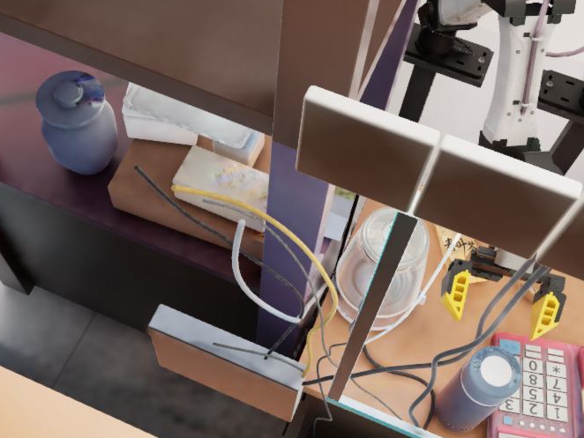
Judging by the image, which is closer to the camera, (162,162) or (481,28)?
(162,162)

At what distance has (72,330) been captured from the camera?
1.55 m

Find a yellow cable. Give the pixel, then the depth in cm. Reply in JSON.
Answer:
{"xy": [332, 286], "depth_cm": 83.1}

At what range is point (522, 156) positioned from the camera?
994 millimetres

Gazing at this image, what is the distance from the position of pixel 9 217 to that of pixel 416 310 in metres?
0.68

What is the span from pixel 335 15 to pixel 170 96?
23.2cm

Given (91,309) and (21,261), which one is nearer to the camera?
(21,261)

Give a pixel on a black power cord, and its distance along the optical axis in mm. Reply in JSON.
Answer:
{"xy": [543, 269], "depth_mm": 569}

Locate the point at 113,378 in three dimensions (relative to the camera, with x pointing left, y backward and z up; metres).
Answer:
(0.356, -1.510, -0.318)

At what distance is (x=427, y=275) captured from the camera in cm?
117.8

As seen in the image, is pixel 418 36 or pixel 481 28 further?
pixel 481 28

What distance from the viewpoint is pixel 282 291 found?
39.42 inches

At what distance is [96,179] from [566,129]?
2.807 feet

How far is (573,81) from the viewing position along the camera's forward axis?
1361mm

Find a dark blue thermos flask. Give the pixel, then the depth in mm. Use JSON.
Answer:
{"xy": [454, 406], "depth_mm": 993}

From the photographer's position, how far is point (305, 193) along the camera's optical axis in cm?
76.3

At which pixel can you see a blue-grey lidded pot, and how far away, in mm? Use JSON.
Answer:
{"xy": [58, 100], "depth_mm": 970}

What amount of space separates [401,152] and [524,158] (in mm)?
563

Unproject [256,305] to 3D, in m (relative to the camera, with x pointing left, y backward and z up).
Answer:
(0.054, -1.145, -0.130)

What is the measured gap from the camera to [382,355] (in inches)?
43.78

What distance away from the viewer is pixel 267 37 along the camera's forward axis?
2.364ft

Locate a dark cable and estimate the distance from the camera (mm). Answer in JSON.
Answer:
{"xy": [478, 331], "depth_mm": 762}
